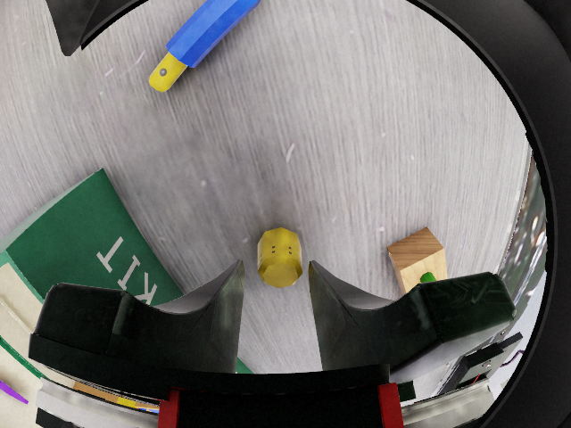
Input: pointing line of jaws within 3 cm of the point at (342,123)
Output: no
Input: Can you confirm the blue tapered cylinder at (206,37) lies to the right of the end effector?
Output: no
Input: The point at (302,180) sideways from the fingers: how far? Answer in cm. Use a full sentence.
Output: The lateral move that lines the hand up with the point at (302,180) is 1.7 cm to the right.
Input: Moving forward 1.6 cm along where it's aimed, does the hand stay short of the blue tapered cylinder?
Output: yes
